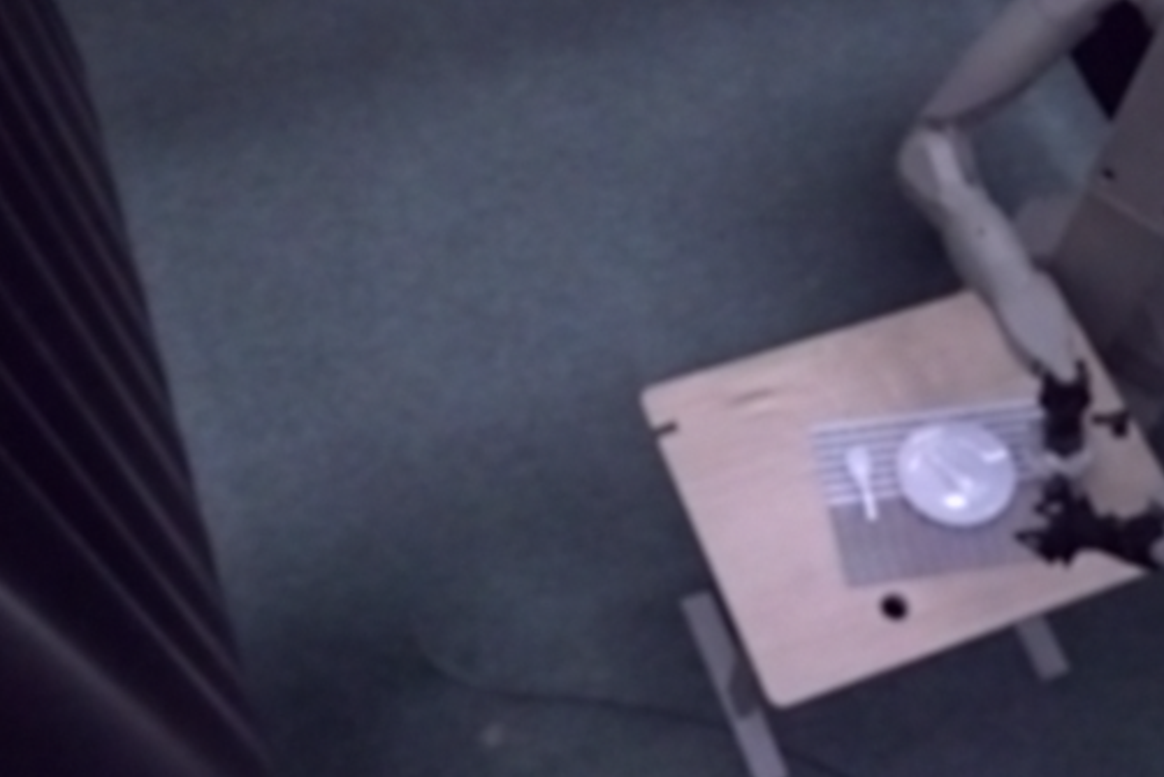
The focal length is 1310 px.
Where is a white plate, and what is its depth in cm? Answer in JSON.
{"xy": [977, 446], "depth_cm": 225.0}
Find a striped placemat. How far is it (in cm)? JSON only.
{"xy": [879, 555], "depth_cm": 216.0}
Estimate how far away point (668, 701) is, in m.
2.676
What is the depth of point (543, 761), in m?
2.602
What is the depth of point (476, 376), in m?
2.925
